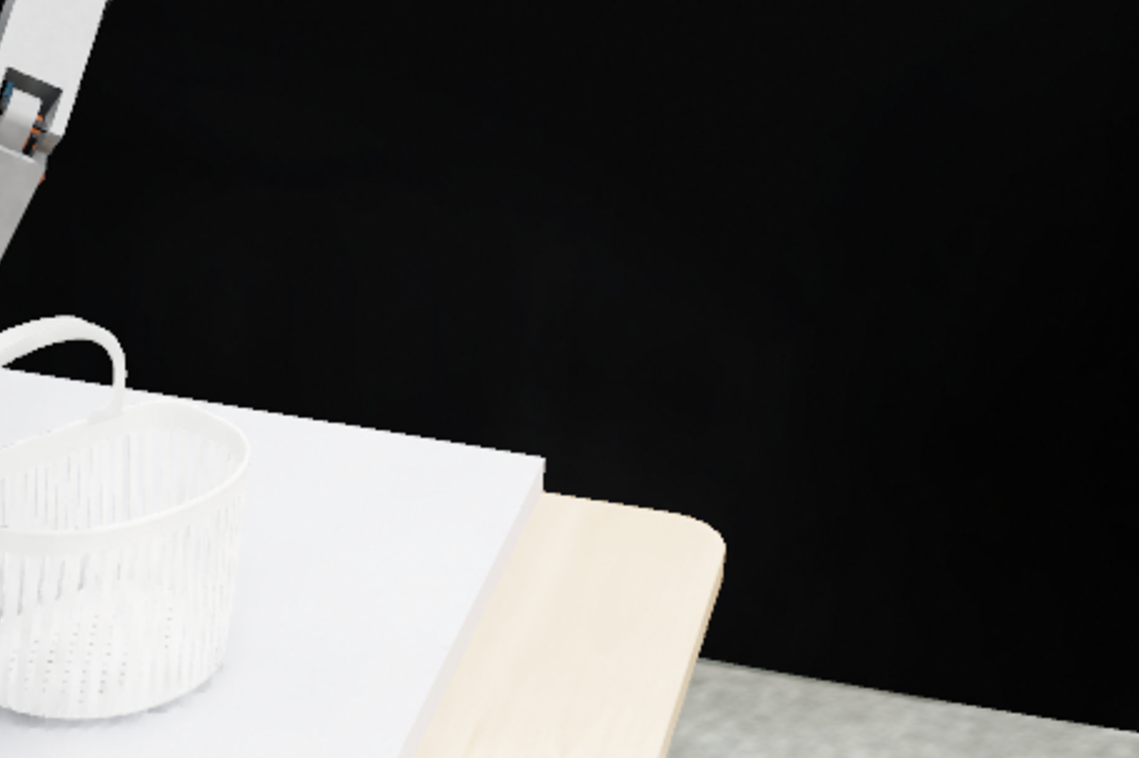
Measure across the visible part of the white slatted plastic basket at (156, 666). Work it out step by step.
Actual span ≈ 16.4 cm
Opposite edges: (59, 717), (104, 330)
Span in the image = √((104 − 59)² + (717 − 330)²) = 390 px
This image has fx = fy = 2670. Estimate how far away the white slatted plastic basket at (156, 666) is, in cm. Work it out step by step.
Depth = focal length × actual span / span in the image = 2670 × 16.4 / 390 = 112.3 cm
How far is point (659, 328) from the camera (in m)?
2.291
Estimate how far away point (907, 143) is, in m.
2.183
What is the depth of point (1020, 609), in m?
2.281
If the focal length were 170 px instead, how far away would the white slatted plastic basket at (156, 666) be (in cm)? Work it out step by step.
Depth = focal length × actual span / span in the image = 170 × 16.4 / 390 = 7.1 cm
